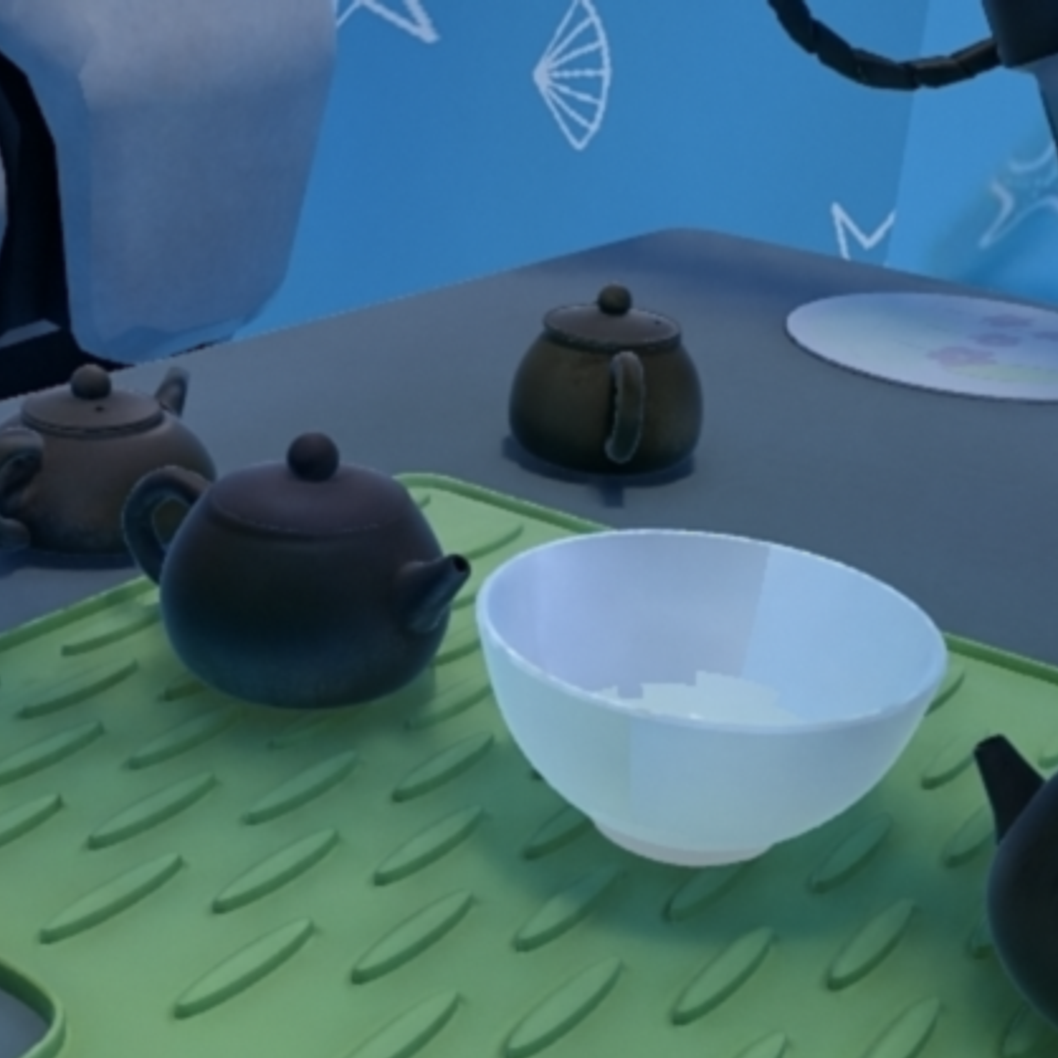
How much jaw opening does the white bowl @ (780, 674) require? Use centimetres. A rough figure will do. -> Looks like 10 cm.
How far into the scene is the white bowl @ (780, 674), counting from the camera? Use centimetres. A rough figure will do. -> It's 48 cm away.
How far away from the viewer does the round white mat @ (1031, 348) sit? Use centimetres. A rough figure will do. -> 90 cm or so.
